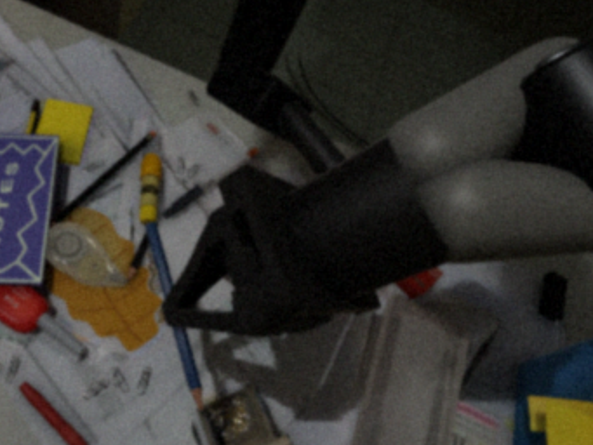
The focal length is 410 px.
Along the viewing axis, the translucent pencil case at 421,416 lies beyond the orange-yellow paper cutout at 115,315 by 72 mm.
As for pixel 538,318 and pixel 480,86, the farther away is pixel 538,318.
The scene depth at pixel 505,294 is 518 mm.
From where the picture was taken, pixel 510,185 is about 174 mm away.
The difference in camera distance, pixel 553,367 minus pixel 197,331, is 103 mm.
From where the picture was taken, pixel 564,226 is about 177 mm away.
